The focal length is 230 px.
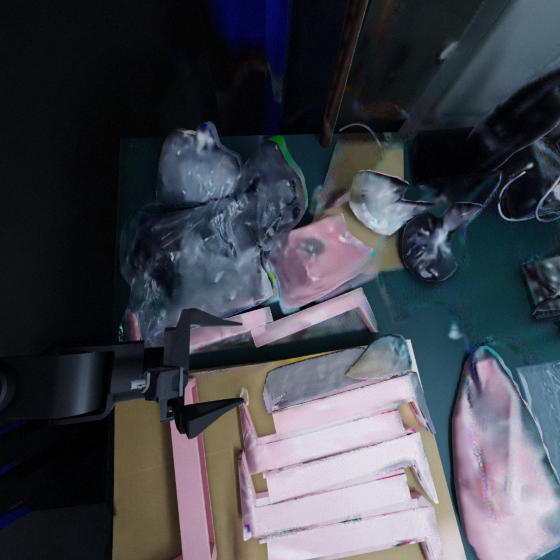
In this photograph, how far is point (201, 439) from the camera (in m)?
0.42

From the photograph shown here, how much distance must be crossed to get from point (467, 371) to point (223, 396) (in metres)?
0.57

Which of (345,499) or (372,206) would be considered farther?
(372,206)

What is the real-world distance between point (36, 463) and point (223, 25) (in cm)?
160.1

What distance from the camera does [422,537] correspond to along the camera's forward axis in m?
0.39

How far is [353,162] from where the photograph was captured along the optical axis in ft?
2.23

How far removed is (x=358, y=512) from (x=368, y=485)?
41 millimetres

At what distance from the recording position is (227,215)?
0.55 m

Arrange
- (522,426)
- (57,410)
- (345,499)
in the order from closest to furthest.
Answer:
(57,410)
(345,499)
(522,426)

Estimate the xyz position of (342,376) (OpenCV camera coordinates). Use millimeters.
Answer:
(123, 189, 463)

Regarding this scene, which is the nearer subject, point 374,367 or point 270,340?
point 374,367

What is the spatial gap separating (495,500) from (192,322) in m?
0.68

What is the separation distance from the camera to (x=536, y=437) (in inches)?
19.15

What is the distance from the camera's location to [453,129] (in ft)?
2.27

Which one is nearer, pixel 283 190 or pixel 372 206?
pixel 283 190

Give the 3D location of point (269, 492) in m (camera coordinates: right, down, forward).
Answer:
(-0.016, 0.338, 0.381)

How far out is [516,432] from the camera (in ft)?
1.62

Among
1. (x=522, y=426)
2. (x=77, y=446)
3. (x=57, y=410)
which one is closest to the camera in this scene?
(x=57, y=410)

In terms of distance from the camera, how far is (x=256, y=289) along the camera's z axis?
556 millimetres

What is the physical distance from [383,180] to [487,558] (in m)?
0.81

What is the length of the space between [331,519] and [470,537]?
14.15 inches

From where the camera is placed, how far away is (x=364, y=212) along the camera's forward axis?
0.59 metres

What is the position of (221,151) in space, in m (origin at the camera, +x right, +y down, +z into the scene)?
(-0.135, -0.302, 0.544)
